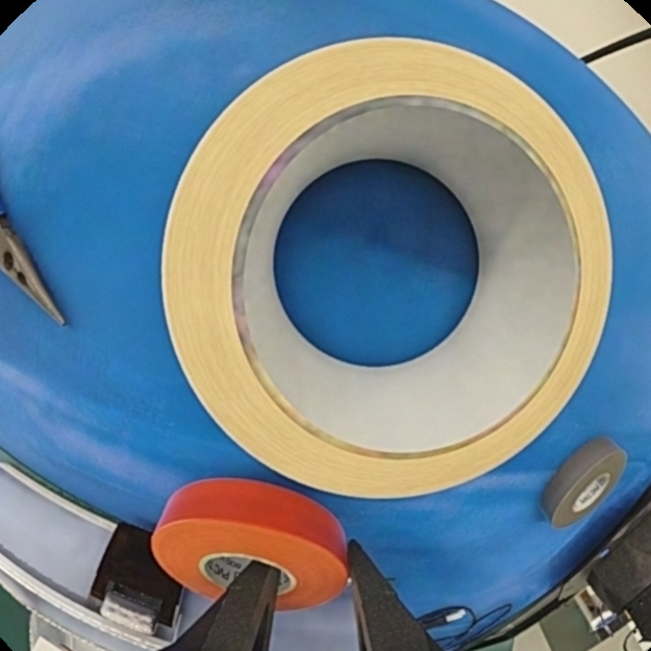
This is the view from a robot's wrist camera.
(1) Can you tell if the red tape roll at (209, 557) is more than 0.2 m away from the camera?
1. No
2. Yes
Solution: 1. No
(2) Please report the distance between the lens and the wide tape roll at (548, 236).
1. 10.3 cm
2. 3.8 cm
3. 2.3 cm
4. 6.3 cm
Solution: 4. 6.3 cm
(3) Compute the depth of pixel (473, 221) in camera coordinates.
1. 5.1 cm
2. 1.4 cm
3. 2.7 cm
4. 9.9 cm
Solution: 4. 9.9 cm
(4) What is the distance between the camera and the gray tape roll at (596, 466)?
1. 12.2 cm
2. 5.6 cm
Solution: 1. 12.2 cm
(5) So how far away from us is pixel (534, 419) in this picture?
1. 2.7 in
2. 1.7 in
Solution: 1. 2.7 in
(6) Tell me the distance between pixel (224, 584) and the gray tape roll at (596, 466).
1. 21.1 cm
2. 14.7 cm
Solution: 1. 21.1 cm
